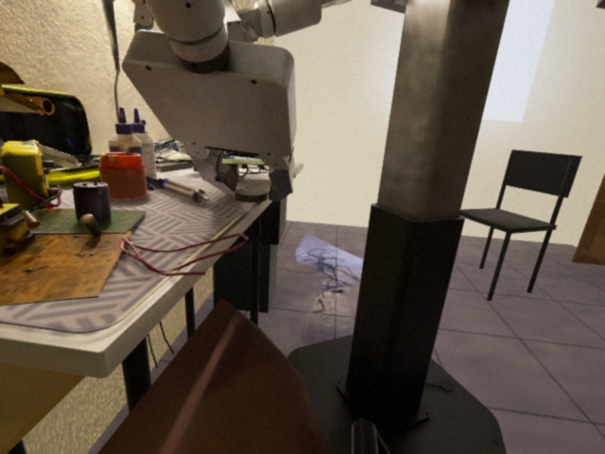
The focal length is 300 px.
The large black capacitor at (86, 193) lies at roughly 33 cm from the camera.
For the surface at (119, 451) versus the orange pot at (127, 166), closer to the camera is the surface at (119, 451).
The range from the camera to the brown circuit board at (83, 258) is 26 cm.
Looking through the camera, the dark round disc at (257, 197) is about 51 cm away.
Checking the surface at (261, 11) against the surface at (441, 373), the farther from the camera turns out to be the surface at (441, 373).
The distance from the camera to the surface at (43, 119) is 64 cm.
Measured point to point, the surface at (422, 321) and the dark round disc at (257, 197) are 44 cm apart.
